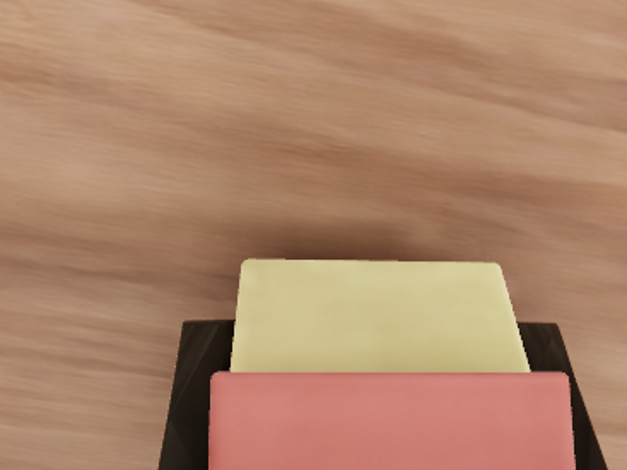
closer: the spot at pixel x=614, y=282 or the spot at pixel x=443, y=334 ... The spot at pixel x=443, y=334.
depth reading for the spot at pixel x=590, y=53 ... 12.0 cm.
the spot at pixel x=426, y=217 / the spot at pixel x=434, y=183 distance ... 0.5 cm.
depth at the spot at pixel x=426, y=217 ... 13.1 cm.
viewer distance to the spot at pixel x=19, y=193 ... 13.0 cm.
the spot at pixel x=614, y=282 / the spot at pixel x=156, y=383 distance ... 6.1 cm.
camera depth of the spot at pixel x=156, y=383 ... 14.4 cm.
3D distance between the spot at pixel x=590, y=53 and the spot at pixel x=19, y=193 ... 6.9 cm.
